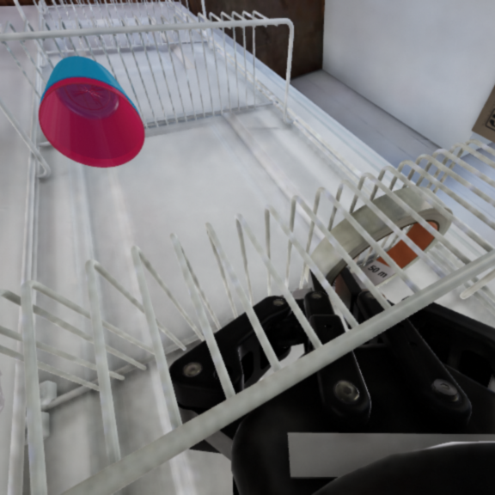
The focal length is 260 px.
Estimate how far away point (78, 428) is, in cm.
15.1
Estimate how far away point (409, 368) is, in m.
0.07
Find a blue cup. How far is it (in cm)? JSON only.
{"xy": [78, 66], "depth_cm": 23.2}
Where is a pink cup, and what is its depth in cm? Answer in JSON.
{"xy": [88, 116], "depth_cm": 28.9}
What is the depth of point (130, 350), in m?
0.19
